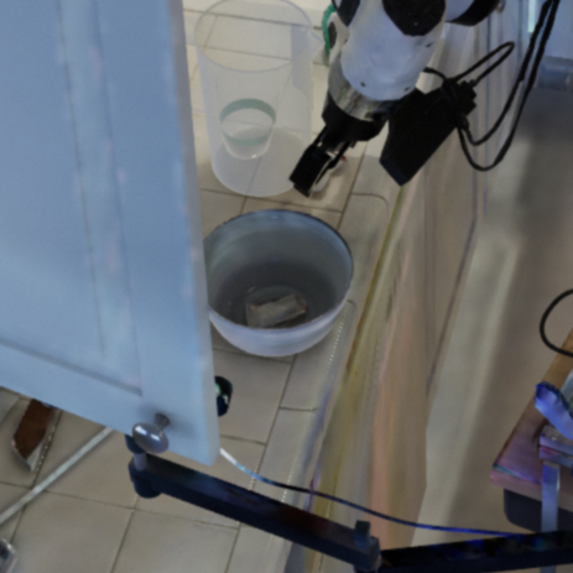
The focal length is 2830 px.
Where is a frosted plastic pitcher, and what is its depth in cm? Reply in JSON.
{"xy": [255, 112], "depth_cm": 308.9}
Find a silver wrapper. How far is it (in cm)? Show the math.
Pixel: (279, 316)
Opposite edges: (246, 318), (306, 305)
Apparent span = √((306 − 246)² + (318 − 305)²) = 61 px
True span ≈ 6.7 cm
Distance = focal length × true span ÷ apparent span = 2830 × 6.7 ÷ 61 = 310.8 cm
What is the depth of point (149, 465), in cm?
268.4
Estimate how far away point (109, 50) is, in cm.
203.0
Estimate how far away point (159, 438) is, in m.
2.301
